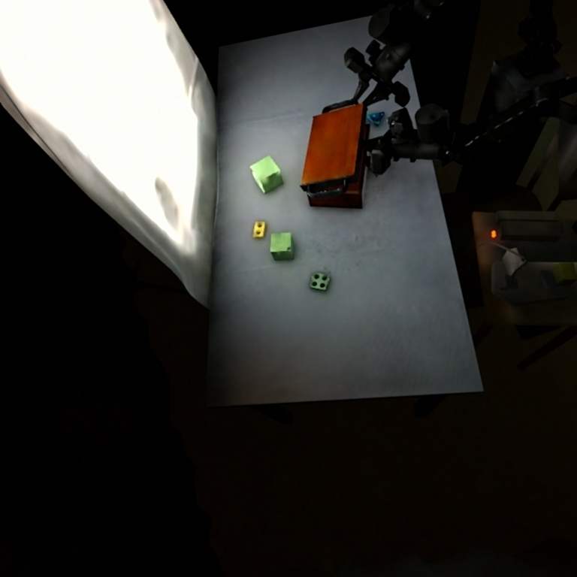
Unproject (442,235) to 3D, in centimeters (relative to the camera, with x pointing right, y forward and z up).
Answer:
(37.0, 101.4, 12.7)

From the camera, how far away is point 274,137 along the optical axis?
4.036ft

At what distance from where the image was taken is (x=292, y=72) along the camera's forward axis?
51.95 inches

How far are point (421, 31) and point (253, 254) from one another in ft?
2.037

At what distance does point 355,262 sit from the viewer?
1027 millimetres

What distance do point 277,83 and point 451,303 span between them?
86.3cm

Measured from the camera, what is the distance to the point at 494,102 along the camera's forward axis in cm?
125.9

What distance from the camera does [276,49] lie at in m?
1.373

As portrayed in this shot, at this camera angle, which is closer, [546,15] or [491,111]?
[546,15]

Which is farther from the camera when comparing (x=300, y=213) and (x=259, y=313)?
(x=300, y=213)

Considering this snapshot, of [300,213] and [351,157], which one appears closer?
[351,157]

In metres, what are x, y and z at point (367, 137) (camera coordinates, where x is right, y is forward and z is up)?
(0.204, 1.083, 0.387)

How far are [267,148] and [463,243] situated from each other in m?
0.818

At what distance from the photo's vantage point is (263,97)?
1301 mm

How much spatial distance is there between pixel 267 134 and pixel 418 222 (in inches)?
20.48

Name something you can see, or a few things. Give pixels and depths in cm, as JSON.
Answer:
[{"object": "green block", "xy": [281, 245], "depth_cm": 102.5}, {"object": "wooden box", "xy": [334, 160], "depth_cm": 100.7}, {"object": "green cube", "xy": [263, 172], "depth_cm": 111.0}]

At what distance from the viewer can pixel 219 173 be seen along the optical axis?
1.214m

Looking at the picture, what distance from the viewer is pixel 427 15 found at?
88.0 cm
